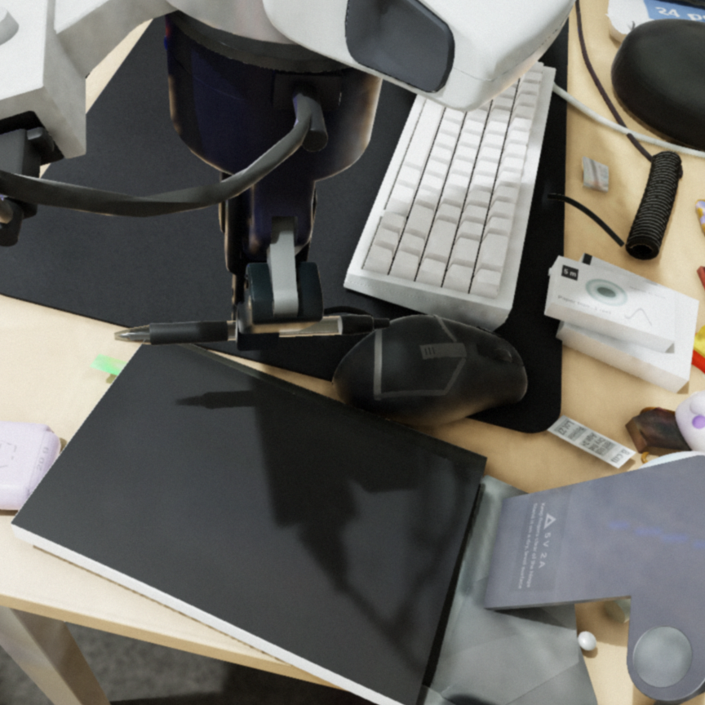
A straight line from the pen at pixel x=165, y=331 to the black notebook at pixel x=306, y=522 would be 12.5 cm long.
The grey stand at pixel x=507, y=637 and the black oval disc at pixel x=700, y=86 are 55.5 cm apart.
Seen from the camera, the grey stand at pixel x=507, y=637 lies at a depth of 37.6 cm.
